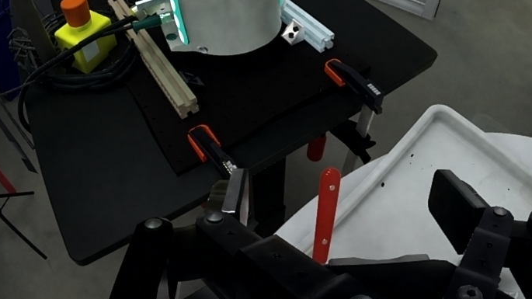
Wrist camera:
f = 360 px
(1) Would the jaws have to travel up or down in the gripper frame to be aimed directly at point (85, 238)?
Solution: Down
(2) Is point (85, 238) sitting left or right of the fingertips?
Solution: Left
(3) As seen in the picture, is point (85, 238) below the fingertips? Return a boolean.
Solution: True
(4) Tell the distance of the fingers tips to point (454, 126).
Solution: About 0.421 metres
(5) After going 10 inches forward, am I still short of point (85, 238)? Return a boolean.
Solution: False
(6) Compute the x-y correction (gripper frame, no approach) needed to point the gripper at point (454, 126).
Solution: 0.247 metres right, 0.080 metres down
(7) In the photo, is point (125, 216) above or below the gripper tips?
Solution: Below
